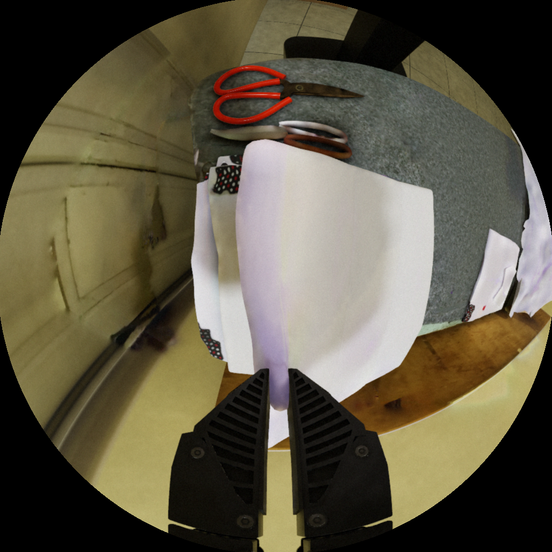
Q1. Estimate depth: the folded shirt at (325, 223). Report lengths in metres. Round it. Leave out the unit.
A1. 0.10

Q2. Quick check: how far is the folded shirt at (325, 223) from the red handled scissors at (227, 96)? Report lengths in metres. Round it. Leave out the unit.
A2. 0.26

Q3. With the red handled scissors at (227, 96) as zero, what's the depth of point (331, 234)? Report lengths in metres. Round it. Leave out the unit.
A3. -0.07

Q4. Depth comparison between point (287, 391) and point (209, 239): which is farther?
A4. point (209, 239)

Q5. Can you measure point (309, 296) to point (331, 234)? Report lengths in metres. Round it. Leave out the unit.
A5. 0.04

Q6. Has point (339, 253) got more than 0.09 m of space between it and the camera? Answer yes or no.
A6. yes

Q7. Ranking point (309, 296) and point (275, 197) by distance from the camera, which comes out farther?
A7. point (309, 296)

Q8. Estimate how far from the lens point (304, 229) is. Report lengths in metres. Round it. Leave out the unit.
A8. 0.09

